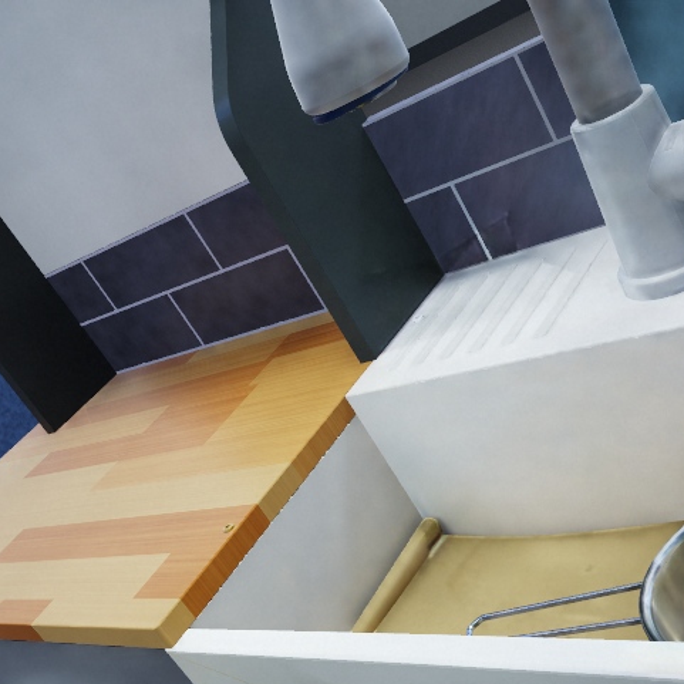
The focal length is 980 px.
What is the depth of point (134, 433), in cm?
64.1
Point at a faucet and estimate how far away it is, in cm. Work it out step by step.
Position in the image: (323, 77)
Endpoints: (286, 67), (392, 21)
Size in pixels = sqrt((392 - 286)**2 + (67 - 21)**2) = 116 px
True size ~ 3.4 cm
Distance = focal length * true size / size in pixels = 980 * 3.4 / 116 = 28.7 cm
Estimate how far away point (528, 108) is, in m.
0.47
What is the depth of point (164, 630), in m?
0.41
